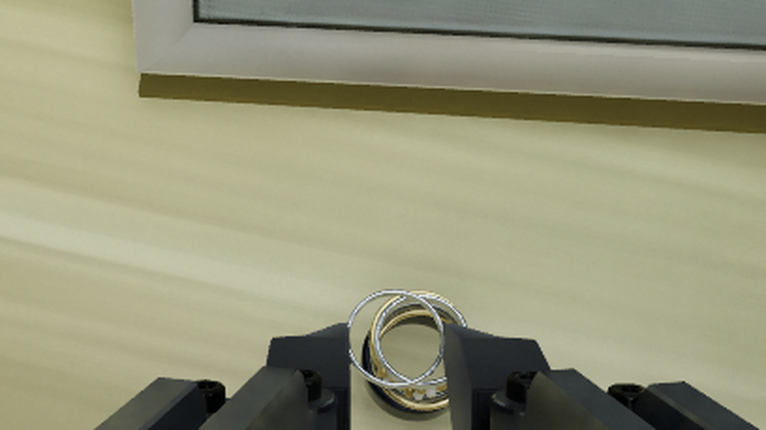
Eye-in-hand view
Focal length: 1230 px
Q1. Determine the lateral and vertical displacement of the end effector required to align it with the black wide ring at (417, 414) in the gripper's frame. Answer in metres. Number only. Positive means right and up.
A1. 0.006, -0.023

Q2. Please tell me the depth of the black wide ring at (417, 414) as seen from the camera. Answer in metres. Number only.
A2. 0.253

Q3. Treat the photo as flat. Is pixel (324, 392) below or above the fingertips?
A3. below

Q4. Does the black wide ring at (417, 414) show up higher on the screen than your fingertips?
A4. no

